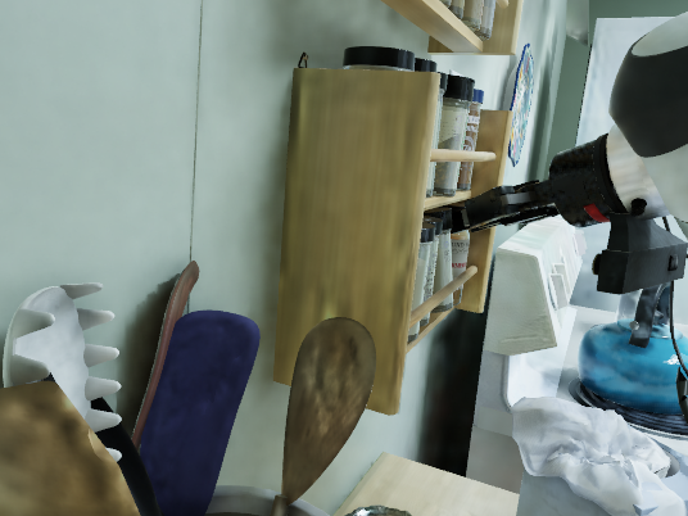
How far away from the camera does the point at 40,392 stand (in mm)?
169

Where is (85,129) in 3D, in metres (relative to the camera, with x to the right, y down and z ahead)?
(-0.111, -0.055, 0.242)

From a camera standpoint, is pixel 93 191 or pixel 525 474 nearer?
pixel 93 191

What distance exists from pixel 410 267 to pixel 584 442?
0.245 m

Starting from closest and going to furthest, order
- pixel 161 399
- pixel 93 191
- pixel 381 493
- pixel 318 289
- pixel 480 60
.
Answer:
pixel 93 191 < pixel 161 399 < pixel 318 289 < pixel 381 493 < pixel 480 60

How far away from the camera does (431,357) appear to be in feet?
3.046

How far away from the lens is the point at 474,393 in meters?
1.410

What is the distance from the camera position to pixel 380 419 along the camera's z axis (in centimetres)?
71.7

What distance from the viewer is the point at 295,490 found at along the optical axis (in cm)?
30.5

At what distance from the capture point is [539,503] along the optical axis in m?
0.513

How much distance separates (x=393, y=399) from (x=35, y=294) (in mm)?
259

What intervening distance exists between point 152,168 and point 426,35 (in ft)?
1.486

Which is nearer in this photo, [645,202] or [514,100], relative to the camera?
[645,202]

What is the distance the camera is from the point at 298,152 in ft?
1.304

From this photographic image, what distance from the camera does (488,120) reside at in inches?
25.22

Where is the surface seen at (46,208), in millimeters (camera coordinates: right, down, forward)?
(-122, -20, 231)

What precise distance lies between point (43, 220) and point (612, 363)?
2.889 ft
